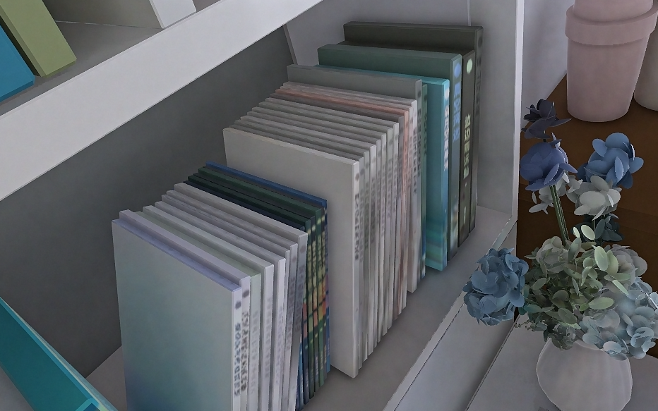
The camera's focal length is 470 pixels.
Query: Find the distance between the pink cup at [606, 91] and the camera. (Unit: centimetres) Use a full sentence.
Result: The pink cup at [606, 91] appears at a camera distance of 60cm.
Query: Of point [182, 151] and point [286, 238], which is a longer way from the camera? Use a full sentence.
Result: As for point [182, 151] and point [286, 238], the farther away is point [182, 151].
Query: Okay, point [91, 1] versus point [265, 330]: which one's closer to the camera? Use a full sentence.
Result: Between point [91, 1] and point [265, 330], the one that comes first in depth is point [91, 1].
